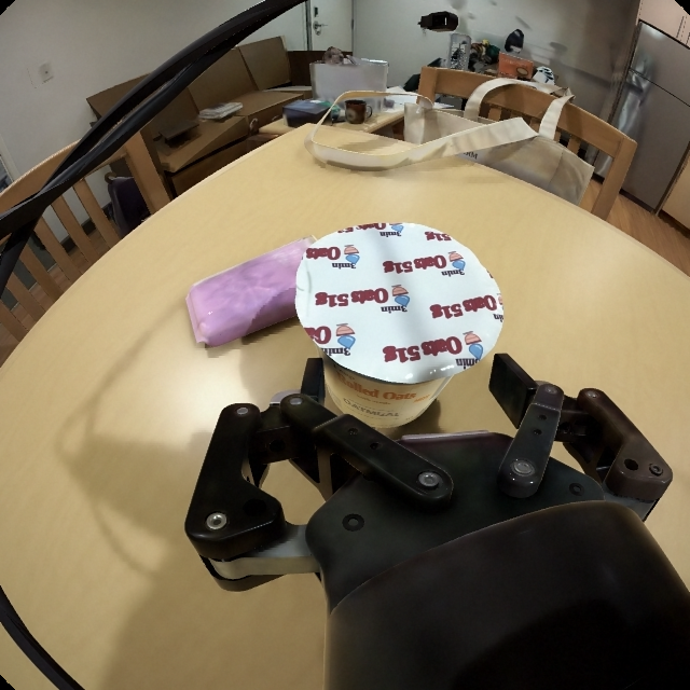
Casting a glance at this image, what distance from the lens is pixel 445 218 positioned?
1.028 feet

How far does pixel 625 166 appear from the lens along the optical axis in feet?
1.360

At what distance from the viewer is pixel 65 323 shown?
24.1 centimetres

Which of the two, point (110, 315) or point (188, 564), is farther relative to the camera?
point (110, 315)

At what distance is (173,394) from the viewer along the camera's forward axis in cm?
20.4

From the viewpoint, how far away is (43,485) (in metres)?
0.157

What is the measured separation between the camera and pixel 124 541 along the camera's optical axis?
14.6cm

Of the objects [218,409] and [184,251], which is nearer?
[218,409]

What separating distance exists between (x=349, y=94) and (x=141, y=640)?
59.8 cm

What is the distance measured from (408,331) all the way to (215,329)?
14.1 cm

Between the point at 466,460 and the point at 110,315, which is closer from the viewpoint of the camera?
the point at 466,460

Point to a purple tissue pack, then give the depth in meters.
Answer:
[229,291], 0.225 meters

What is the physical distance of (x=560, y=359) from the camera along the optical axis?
0.218 metres

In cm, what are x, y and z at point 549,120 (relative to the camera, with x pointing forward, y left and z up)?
(41.0, -36.4, 40.0)

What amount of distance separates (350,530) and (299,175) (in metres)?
0.396

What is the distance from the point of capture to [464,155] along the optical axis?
0.448 metres

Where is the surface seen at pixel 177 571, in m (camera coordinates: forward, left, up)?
(0.140, 0.096, -0.130)

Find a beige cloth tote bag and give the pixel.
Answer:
(511, 152)

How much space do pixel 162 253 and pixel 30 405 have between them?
0.197 metres
